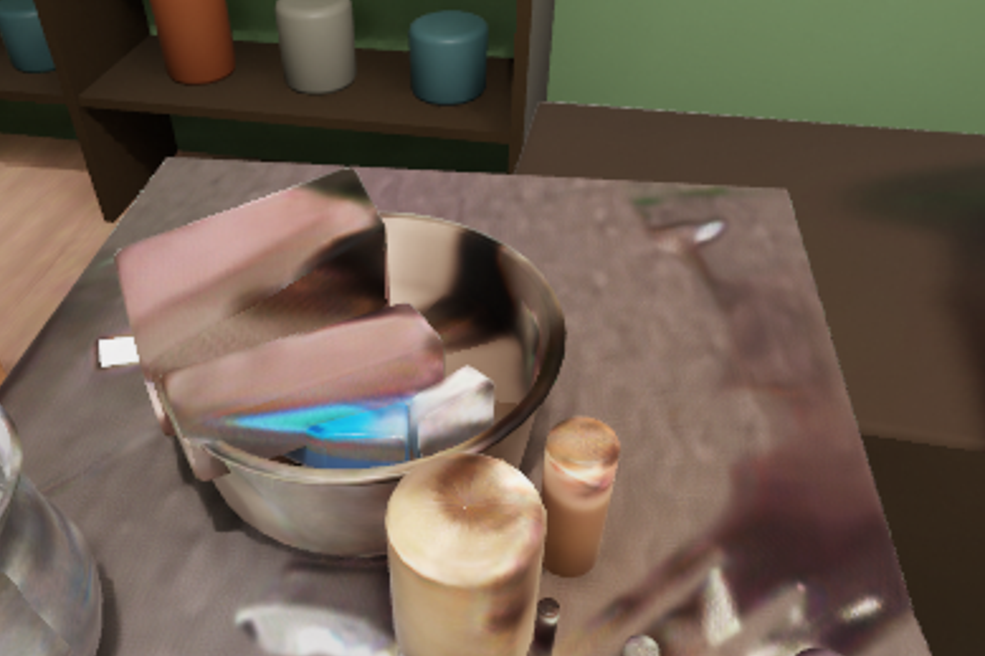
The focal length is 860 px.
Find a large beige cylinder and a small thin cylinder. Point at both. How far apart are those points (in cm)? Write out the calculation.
Large beige cylinder: at (469, 596), depth ≈ 29.6 cm
Small thin cylinder: at (545, 621), depth ≈ 29.3 cm
Difference across the image ≈ 2.7 cm
Depth difference = 29.6 − 29.3 = 0.3 cm
Distance = √(difference across the image² + depth difference²) = √(2.7² + 0.3²) = 2.7 cm
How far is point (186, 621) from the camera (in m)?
0.379
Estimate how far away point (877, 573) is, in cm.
37.7
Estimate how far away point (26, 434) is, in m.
0.469
